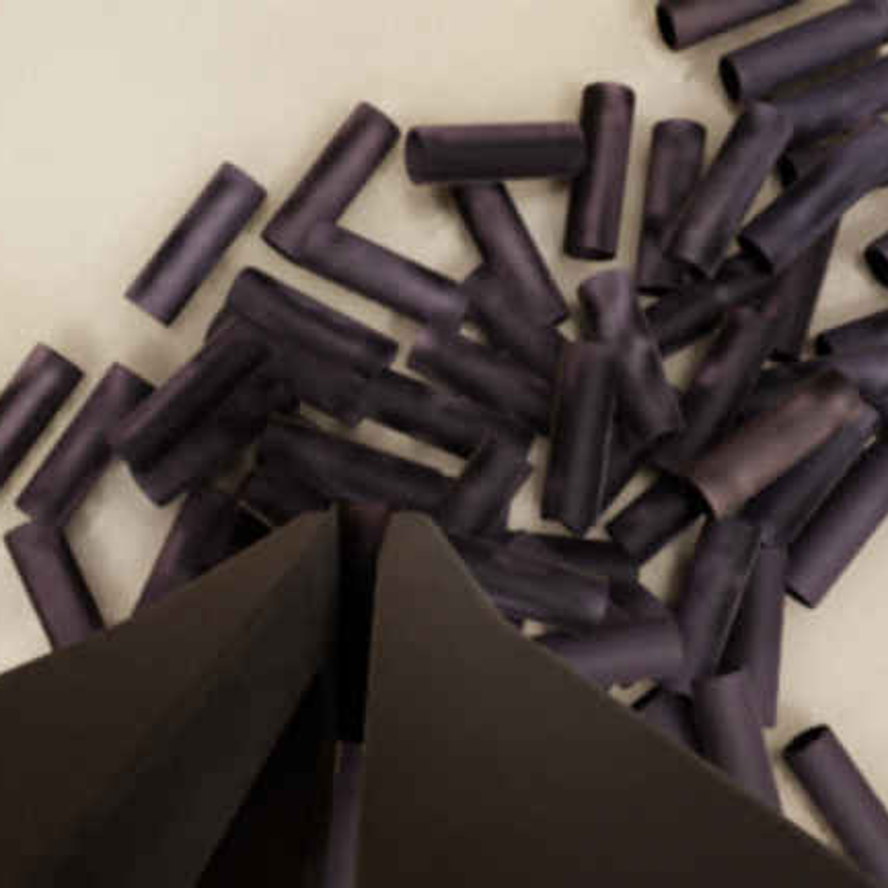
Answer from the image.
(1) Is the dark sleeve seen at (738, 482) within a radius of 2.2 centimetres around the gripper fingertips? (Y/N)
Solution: N
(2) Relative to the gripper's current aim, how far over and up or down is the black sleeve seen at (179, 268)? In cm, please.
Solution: Jog 2.5 centimetres left and 1.2 centimetres up.
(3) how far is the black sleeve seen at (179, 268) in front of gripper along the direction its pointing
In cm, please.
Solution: It's 4.5 centimetres.
